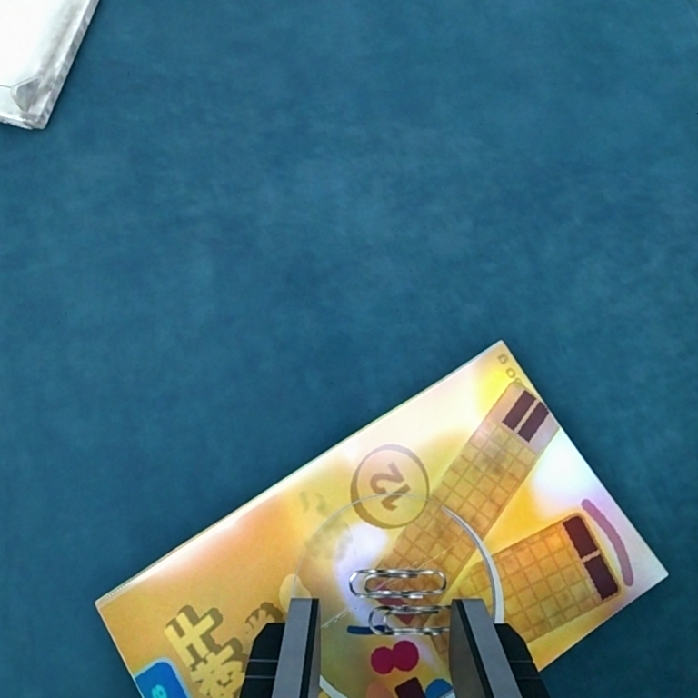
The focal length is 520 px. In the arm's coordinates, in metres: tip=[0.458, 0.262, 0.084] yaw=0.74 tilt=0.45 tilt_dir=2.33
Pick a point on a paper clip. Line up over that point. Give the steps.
Paper clip: pixel (414, 609)
Going straight down, the gripper lands at: (379, 608)
Gap right in the image ≈ 0.010 m
Gap up in the image ≈ 0.000 m
Image right, in the arm's axes = (cos(yaw), sin(yaw)) = (cos(0.74), sin(0.74)) = (0.738, 0.674)
Image up, in the arm's axes = (-sin(yaw), cos(yaw)) = (-0.674, 0.738)
Move = gap right × image right + gap up × image up = 0.010 × (0.738, 0.674) + 0.000 × (-0.674, 0.738) = (0.007, 0.007) m
Target = tip + move = (0.458, 0.262) + (0.007, 0.007) = (0.465, 0.269) m
Distance to move = √(0.007² + 0.007²) = 0.010 m
Lined up already (within 0.02 m)? 0.010 < 0.02, so yes
